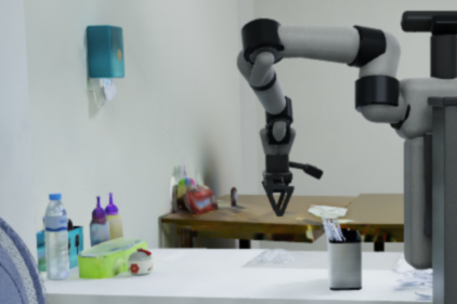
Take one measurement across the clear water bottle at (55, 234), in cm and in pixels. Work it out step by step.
Actual size: about 23.8 cm
Opposite edges: (54, 193), (58, 280)
Size in pixels = sqrt((58 - 54)^2 + (280 - 193)^2) = 87 px
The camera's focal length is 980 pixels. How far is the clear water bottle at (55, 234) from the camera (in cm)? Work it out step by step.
Distance from the camera = focal length * actual size / size in pixels = 980 * 23.8 / 87 = 268.1 cm
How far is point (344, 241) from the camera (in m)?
2.510
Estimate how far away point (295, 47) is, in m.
2.019
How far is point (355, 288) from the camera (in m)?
2.528
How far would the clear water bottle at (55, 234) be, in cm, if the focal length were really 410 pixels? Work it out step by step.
Distance from the camera = focal length * actual size / size in pixels = 410 * 23.8 / 87 = 112.2 cm
